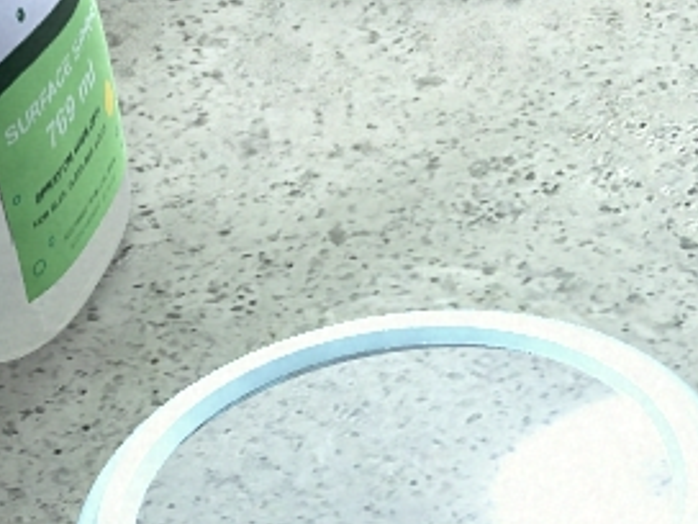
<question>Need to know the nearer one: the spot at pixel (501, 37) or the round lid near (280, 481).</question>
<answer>The round lid near (280, 481).</answer>
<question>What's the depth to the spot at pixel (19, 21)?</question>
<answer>7.5 feet.</answer>
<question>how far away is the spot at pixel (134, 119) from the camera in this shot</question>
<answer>8.0 feet.</answer>
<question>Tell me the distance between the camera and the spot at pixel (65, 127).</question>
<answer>7.6 feet.</answer>
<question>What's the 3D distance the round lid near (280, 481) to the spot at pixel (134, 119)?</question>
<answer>1.2 feet.</answer>
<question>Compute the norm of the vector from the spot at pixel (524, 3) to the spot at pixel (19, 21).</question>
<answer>0.8 feet.</answer>
